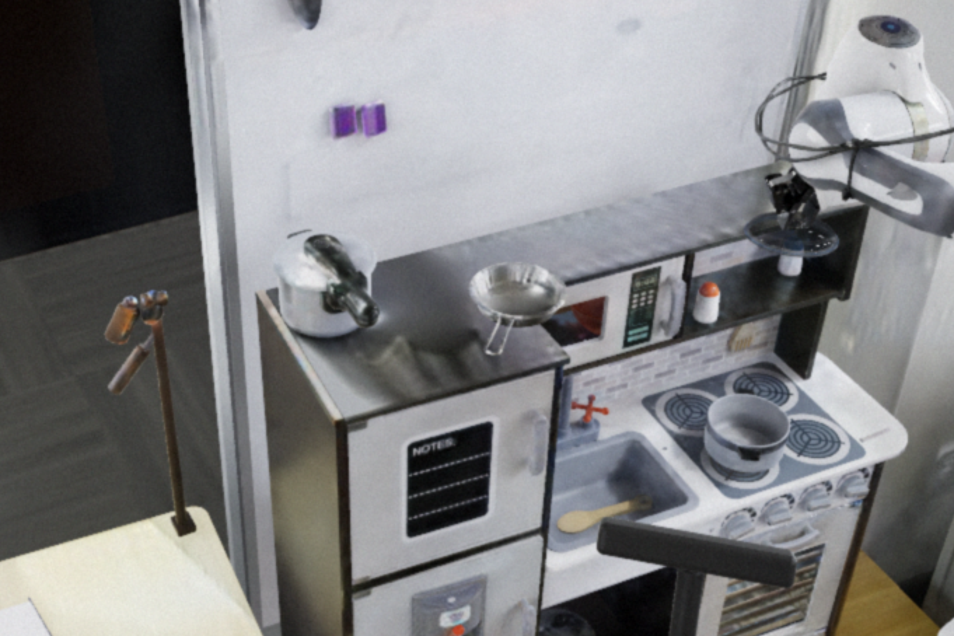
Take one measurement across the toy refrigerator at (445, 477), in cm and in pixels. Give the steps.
True size ~ 26.0 cm
Opposite edges: (350, 505), (547, 449)
Size in the image = sqrt((547 - 350)**2 + (505 - 449)**2) = 205 px
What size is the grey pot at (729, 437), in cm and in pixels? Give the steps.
True size ~ 12.1 cm
Opposite edges: (706, 420), (787, 440)
Size in the image = sqrt((787 - 706)**2 + (440 - 420)**2) = 83 px
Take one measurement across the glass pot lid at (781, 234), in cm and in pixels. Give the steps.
True size ~ 11.8 cm
Opposite edges: (745, 234), (836, 234)
Size in the image = 836 - 745 = 91 px
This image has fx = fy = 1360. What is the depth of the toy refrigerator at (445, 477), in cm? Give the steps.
Distance from the camera = focal length * true size / size in the image = 1360 * 26.0 / 205 = 172.5 cm
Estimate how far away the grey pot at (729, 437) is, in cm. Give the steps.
Distance from the camera = focal length * true size / size in the image = 1360 * 12.1 / 83 = 198.3 cm
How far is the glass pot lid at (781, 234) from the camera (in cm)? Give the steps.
Distance from the camera = focal length * true size / size in the image = 1360 * 11.8 / 91 = 176.4 cm
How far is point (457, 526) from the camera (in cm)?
179.4
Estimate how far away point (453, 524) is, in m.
1.790
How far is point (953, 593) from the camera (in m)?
2.581
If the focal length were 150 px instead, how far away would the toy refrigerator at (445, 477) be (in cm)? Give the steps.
Distance from the camera = focal length * true size / size in the image = 150 * 26.0 / 205 = 19.0 cm
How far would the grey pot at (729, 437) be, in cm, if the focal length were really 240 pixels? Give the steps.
Distance from the camera = focal length * true size / size in the image = 240 * 12.1 / 83 = 35.0 cm
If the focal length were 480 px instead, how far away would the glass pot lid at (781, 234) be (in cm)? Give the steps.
Distance from the camera = focal length * true size / size in the image = 480 * 11.8 / 91 = 62.2 cm
